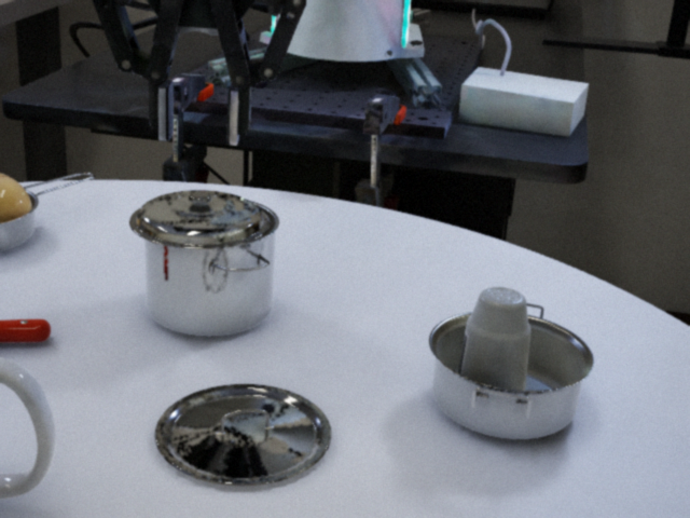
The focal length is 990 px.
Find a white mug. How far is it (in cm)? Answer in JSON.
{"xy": [45, 438], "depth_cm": 47.4}
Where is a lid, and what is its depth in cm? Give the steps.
Location: (219, 222)
Endpoints: (129, 219), (269, 219)
Apparent size = 269 - 129 = 140 px
Physical size ~ 9.5 cm
Depth = focal length * physical size / apparent size = 990 * 9.5 / 140 = 67.2 cm
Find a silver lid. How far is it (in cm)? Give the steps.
Location: (268, 421)
Endpoints: (154, 434), (331, 434)
Apparent size = 331 - 154 = 177 px
Physical size ~ 10.0 cm
Depth = focal length * physical size / apparent size = 990 * 10.0 / 177 = 55.9 cm
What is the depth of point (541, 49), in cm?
142.4
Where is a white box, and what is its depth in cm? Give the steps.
Location: (490, 103)
Endpoints: (460, 93), (584, 110)
Apparent size = sqrt((584 - 460)**2 + (110 - 93)**2) = 125 px
Physical size ~ 13.7 cm
Depth = focal length * physical size / apparent size = 990 * 13.7 / 125 = 108.5 cm
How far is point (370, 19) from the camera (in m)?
1.054
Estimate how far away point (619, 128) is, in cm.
208.3
